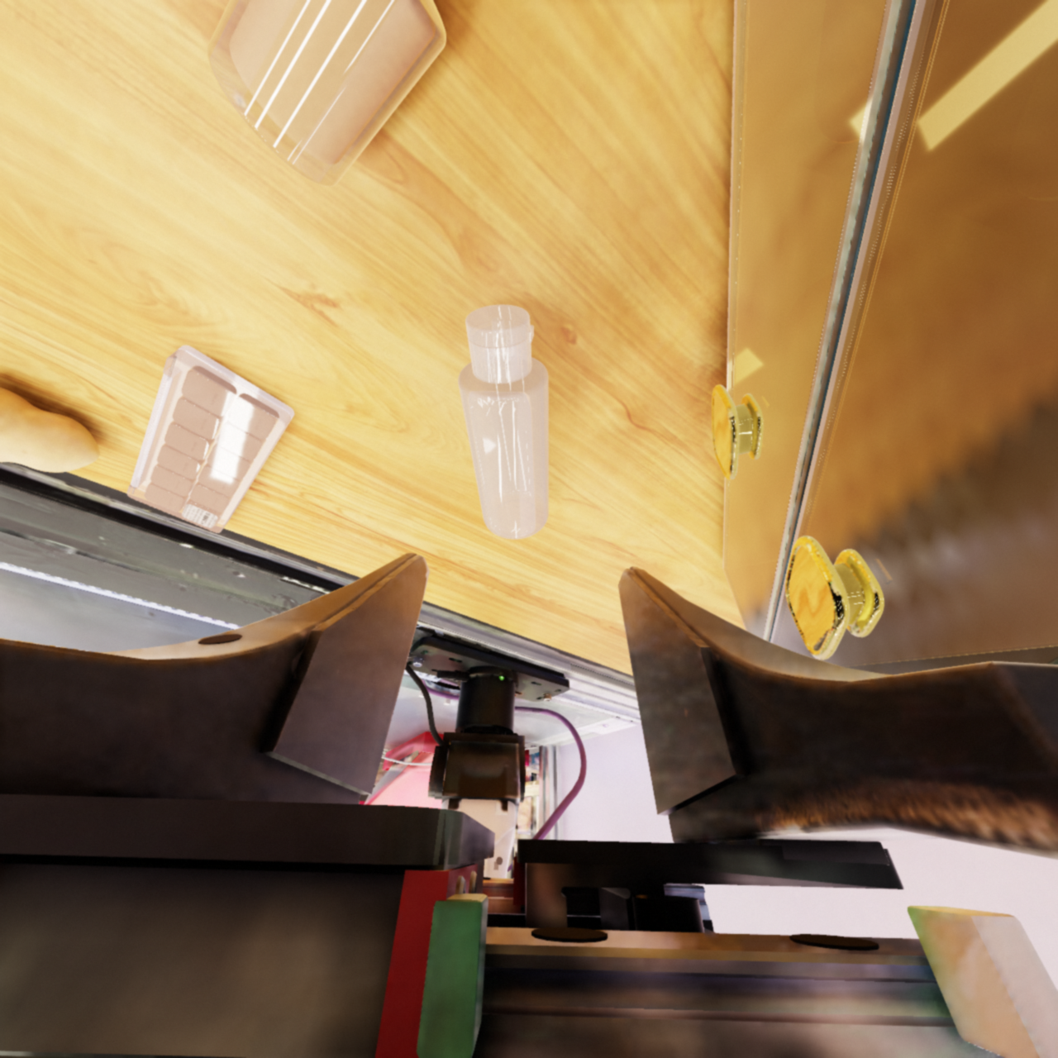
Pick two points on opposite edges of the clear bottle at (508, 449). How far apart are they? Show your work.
True size ≈ 3.9 cm
Edges: (471, 452), (548, 446)
Size in pixels = √((548 - 471)² + (452 - 446)²) = 77 px
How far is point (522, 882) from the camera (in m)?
0.083
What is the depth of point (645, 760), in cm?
60.9
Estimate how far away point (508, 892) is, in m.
0.087
